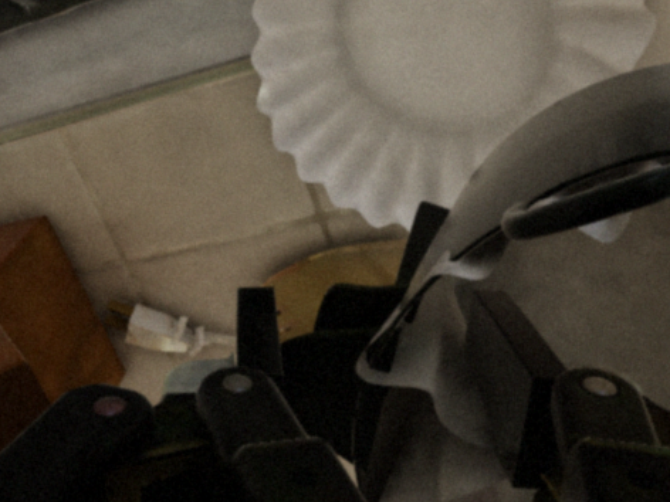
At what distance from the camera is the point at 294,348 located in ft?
0.508

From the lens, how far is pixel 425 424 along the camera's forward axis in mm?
184

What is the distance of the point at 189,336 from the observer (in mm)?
455

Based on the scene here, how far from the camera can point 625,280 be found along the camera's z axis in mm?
200

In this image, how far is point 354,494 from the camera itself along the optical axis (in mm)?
93

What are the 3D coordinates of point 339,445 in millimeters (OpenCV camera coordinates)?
(1, 38, 164)

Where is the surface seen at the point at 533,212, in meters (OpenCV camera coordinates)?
(0.027, -0.005, 0.121)

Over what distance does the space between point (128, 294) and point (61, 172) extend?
76mm

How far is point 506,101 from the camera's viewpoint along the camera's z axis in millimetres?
376

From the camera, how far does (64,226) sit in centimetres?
44.3

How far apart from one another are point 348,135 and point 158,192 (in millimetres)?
110

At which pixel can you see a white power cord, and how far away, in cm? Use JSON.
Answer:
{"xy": [162, 326], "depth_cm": 45.0}

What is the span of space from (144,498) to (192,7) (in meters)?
0.311

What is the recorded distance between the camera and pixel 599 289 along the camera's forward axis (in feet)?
0.664
